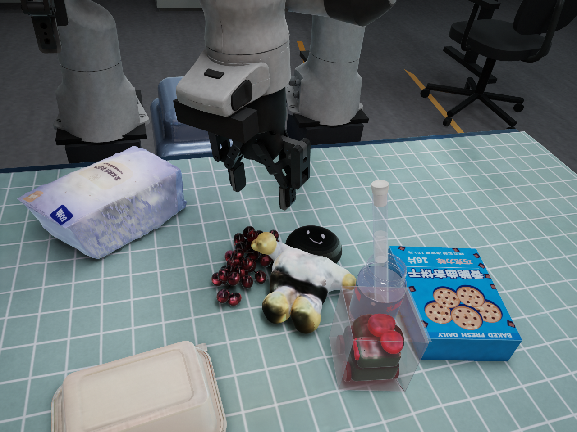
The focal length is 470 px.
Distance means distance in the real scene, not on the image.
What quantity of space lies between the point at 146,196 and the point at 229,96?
308 millimetres

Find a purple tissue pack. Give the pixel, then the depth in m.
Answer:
(117, 193), 0.663 m

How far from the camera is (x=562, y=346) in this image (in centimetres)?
64.8

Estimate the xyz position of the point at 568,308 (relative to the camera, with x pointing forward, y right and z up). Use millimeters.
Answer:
(704, 422, -140)

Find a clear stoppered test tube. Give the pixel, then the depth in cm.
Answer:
[377, 224], 56.9 cm

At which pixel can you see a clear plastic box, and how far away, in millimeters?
(392, 335), 512 millimeters

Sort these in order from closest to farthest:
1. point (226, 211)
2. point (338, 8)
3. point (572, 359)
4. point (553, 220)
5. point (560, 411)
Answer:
point (338, 8) → point (560, 411) → point (572, 359) → point (226, 211) → point (553, 220)

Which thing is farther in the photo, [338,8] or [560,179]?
[560,179]

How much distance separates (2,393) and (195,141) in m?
0.635

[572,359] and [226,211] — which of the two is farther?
[226,211]

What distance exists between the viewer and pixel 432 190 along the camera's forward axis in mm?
908

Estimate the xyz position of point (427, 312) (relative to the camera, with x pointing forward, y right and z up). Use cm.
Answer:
(60.7, 18.0, -12.6)

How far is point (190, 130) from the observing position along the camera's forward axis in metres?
1.015

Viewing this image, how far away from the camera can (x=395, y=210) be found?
0.848m

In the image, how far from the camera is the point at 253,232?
70.5 cm

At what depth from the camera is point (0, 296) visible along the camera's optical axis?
0.633 m

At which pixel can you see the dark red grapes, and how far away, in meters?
(236,261), 0.676 meters

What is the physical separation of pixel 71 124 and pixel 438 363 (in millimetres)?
789

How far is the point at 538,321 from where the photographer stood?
68.0cm

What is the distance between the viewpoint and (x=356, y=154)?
98.2cm

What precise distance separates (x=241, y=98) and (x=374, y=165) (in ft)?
1.791
